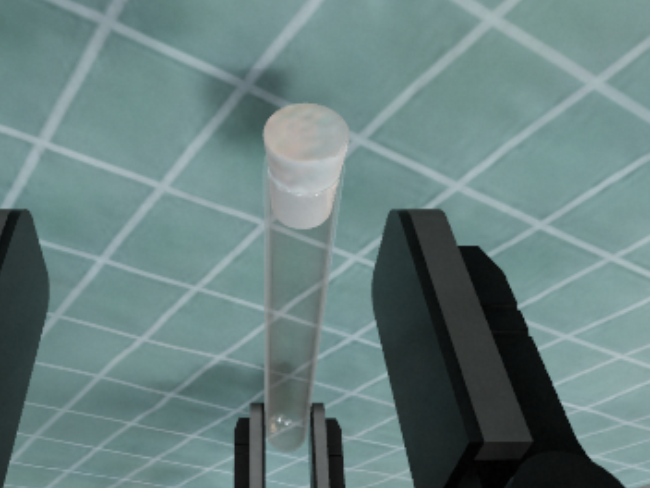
How far is the point at (144, 350) from the clear glass tube at (287, 257)?
About 13.9 cm.
how much deeper in the frame is the point at (144, 350) than the point at (130, 281)
About 4.7 cm.
the depth at the clear glass tube at (287, 257)?
About 17.5 cm.
Any idea how far the point at (477, 80) is from the point at (392, 359)?
About 10.2 cm.
